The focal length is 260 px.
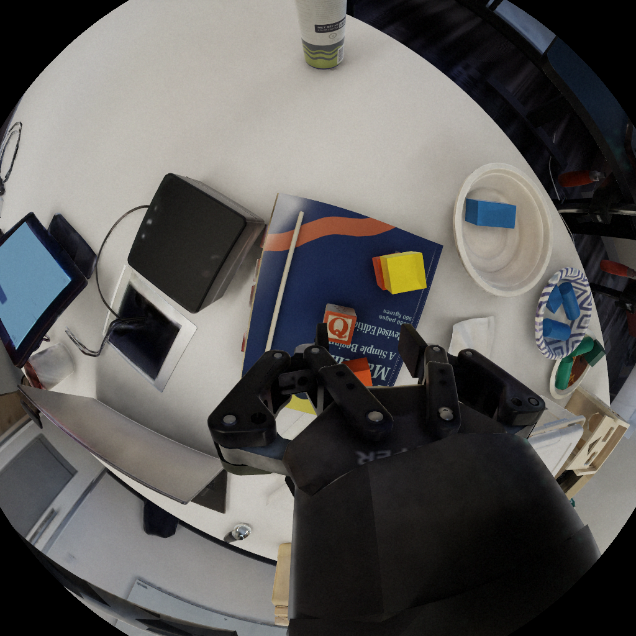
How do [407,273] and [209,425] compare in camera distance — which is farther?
[407,273]

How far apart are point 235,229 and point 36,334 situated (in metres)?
0.330

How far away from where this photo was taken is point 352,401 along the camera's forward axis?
8.2 centimetres

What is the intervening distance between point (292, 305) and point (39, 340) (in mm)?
373

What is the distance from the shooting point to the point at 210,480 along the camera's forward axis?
28.3 centimetres

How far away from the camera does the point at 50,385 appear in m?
0.302

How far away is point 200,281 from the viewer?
0.241 metres

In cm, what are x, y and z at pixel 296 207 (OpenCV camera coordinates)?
(-2.1, -11.0, 23.8)

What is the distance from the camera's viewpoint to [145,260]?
0.773 feet

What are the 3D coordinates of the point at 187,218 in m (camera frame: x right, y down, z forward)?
(-0.132, -0.101, 0.222)

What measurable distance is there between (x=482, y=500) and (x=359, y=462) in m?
0.042

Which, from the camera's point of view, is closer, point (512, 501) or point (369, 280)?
point (512, 501)

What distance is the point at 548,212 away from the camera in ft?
0.655

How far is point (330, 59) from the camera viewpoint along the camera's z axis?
195mm

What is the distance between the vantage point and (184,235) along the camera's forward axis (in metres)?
0.227

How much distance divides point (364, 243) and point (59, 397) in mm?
542

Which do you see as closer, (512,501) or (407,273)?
(512,501)

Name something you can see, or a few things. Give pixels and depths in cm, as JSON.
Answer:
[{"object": "silver laptop", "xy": [84, 423], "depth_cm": 24.3}, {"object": "blue block", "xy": [481, 207], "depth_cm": 22.8}, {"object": "white bowl", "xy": [479, 247], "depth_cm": 27.3}, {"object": "cube", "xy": [336, 331], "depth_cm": 24.1}, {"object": "tablet", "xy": [56, 279], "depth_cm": 23.2}, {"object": "blue cylinder", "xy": [560, 330], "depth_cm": 27.0}]
